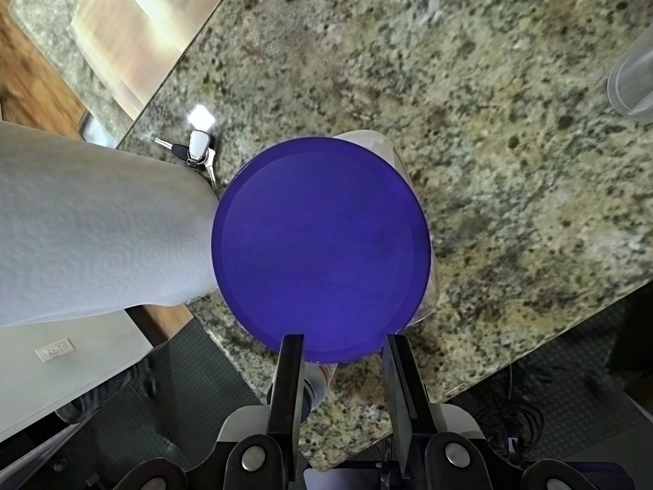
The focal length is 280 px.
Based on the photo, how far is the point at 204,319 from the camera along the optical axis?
372 millimetres

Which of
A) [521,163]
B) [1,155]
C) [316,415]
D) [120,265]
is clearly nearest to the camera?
[1,155]

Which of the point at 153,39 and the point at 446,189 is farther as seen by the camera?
the point at 153,39

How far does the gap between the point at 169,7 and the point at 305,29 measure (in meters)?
0.282

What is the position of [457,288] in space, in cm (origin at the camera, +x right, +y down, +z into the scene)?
(13.3, 4.4, 28.8)

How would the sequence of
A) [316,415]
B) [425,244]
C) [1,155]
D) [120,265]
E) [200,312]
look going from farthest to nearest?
[200,312] → [316,415] → [120,265] → [1,155] → [425,244]

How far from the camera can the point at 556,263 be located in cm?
26.3

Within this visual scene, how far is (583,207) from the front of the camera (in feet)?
0.828

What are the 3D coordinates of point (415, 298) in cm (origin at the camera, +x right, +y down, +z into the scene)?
(4.0, 2.4, 12.8)

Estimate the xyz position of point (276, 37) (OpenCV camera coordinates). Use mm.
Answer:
(-53, -220, 302)

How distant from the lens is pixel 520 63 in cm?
25.1

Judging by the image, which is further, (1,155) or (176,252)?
(176,252)

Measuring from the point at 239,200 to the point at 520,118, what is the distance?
26.2 cm

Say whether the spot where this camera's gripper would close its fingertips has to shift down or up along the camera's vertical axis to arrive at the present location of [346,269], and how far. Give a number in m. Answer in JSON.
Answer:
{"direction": "up", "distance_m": 0.029}

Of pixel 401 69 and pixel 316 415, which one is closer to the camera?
pixel 401 69

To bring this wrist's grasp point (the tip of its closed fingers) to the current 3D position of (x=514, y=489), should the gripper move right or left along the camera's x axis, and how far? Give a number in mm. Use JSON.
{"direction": "right", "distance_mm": 34}

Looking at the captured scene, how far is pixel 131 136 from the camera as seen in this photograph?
0.365 meters

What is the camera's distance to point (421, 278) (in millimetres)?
127

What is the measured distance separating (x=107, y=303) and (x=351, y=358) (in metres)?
0.237

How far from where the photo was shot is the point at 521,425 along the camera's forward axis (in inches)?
24.08

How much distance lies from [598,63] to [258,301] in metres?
0.331

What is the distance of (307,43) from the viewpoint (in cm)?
29.5

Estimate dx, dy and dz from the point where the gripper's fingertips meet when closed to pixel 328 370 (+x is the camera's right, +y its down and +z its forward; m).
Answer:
(-0.005, 0.077, 0.158)

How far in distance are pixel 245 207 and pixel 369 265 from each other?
0.068 meters

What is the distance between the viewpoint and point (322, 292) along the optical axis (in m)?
0.139

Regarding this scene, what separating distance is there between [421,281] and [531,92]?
0.240 m

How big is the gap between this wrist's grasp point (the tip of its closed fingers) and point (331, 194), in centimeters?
6.8
